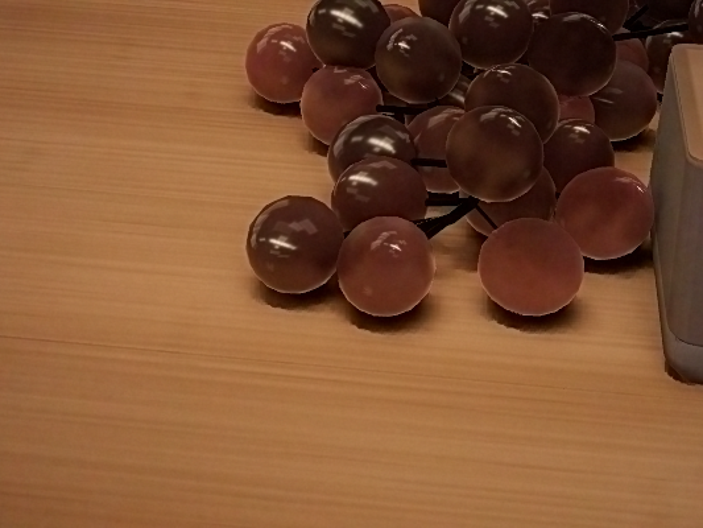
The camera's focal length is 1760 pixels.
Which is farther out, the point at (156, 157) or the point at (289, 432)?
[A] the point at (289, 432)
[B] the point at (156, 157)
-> B
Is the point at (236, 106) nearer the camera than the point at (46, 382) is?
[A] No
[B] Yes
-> A
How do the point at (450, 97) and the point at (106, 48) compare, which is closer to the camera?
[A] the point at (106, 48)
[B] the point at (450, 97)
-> B
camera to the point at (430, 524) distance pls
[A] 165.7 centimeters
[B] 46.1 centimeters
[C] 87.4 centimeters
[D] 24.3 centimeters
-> D
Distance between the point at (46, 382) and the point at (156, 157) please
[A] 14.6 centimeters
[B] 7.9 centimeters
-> B
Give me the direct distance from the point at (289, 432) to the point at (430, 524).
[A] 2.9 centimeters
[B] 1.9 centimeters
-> A
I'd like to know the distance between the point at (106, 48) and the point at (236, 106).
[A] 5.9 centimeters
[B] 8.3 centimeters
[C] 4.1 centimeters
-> C
